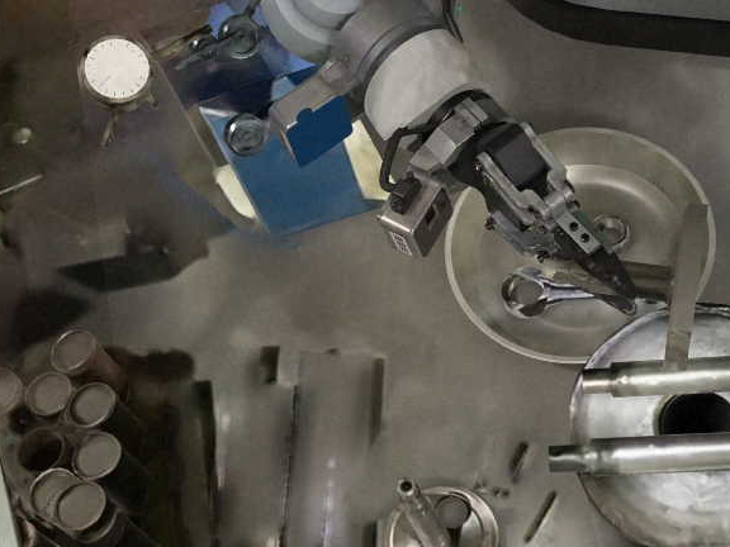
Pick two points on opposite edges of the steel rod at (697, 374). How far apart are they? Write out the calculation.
Real size ~ 2.3 cm
Edges: (697, 357), (699, 393)
Apparent size = sqrt((699 - 697)**2 + (393 - 357)**2) = 36 px
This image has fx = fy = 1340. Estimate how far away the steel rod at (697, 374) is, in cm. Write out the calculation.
Distance = focal length * real size / apparent size = 1340 * 2.3 / 36 = 85.6 cm
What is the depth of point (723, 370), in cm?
84.6
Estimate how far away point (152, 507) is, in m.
1.117
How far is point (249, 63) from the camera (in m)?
1.199
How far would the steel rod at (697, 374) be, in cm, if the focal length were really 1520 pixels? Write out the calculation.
Distance = focal length * real size / apparent size = 1520 * 2.3 / 36 = 97.1 cm
